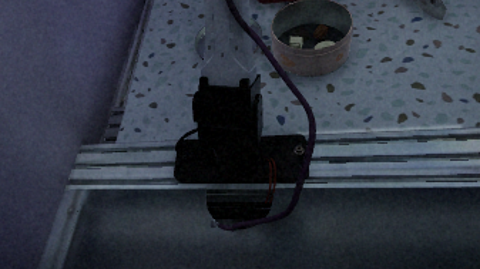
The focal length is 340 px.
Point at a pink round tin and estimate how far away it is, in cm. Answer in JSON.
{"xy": [324, 10], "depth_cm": 63.8}
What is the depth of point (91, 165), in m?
0.608
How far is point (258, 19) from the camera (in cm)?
72.8
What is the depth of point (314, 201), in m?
0.465
